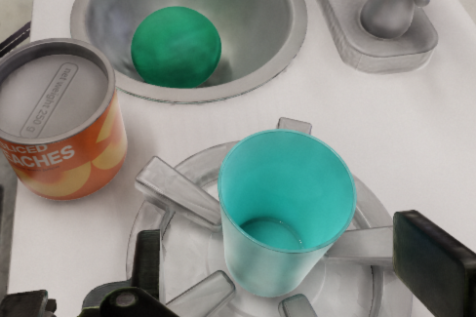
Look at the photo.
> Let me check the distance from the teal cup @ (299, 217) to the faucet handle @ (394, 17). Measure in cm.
About 14.5 cm apart.
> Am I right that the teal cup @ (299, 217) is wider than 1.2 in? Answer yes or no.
yes
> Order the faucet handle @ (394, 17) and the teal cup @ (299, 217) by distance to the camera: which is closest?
Looks like the teal cup.
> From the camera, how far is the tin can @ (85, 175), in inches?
9.7 in, roughly.
